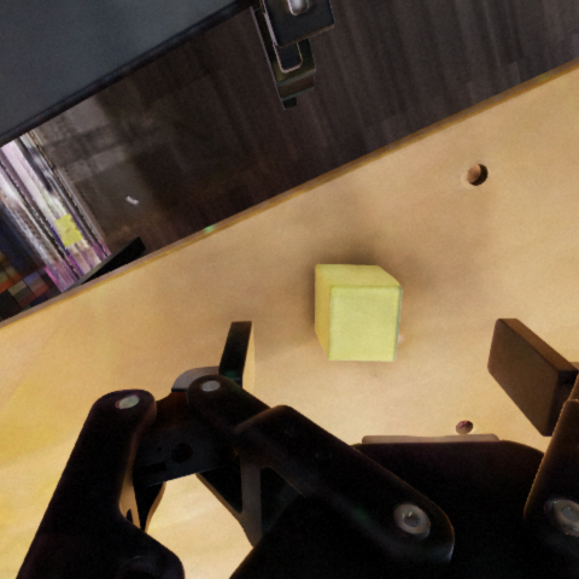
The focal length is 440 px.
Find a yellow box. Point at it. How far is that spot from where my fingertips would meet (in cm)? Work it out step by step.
Where the fingertips would meet: pixel (365, 326), depth: about 16.9 cm
Yellow box: pixel (362, 326), depth: about 17.7 cm
Ahead = object depth - fingertip depth = 17.7 - 16.9 = 0.8 cm
Right of the fingertips: about 0.0 cm
Down from the fingertips: about 0.1 cm
Total distance = sqrt(ahead^2 + right^2 + down^2) = sqrt(0.8^2 + 0.0^2 + 0.1^2) = 0.8 cm
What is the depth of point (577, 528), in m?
0.066
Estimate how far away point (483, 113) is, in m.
0.177
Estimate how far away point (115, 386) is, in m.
0.216
